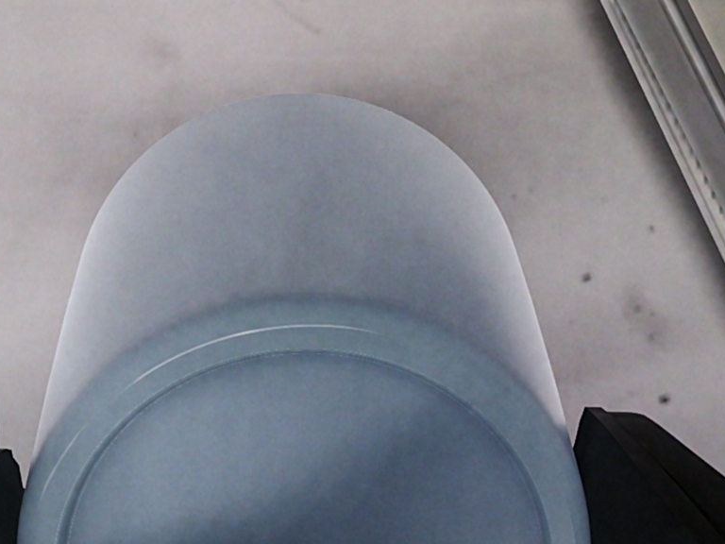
Estimate the distance between the camera and the spot at pixel [480, 370]. (Unit: centimetres)
9.9 cm

So which is further, the spot at pixel [653, 467] or the spot at pixel [685, 135]?
the spot at pixel [685, 135]

Need depth of the spot at pixel [108, 330] from the camera. (Unit: centimetres)
10.8 cm

Camera-wise, the spot at pixel [311, 176] or the spot at pixel [291, 504], which is closer?
the spot at pixel [291, 504]

